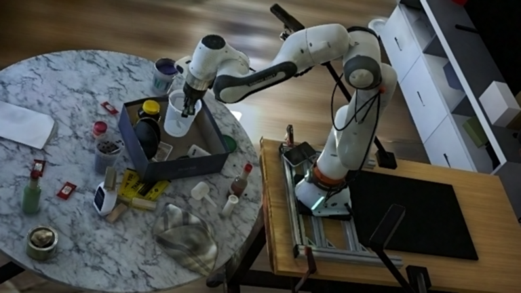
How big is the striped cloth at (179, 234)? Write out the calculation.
Actual size: about 23.7 cm
Edge pixels: (155, 220), (217, 257)
Apparent size = sqrt((217 - 155)^2 + (257 - 220)^2) = 72 px
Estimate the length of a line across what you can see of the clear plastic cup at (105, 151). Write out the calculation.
Actual size: about 13.6 cm
Edge pixels: (94, 169), (115, 135)
Apparent size = sqrt((115 - 94)^2 + (169 - 135)^2) = 40 px
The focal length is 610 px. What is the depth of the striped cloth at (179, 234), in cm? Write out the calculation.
Distance = focal length * actual size / apparent size = 610 * 23.7 / 72 = 200.8 cm
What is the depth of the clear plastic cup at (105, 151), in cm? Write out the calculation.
Distance = focal length * actual size / apparent size = 610 * 13.6 / 40 = 207.4 cm
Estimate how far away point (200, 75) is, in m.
1.889
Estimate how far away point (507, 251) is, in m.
2.501
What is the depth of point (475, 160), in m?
3.415
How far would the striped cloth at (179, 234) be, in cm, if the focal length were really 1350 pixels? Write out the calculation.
Distance = focal length * actual size / apparent size = 1350 * 23.7 / 72 = 444.4 cm
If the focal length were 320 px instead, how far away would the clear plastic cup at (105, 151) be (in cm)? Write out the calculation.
Distance = focal length * actual size / apparent size = 320 * 13.6 / 40 = 108.8 cm
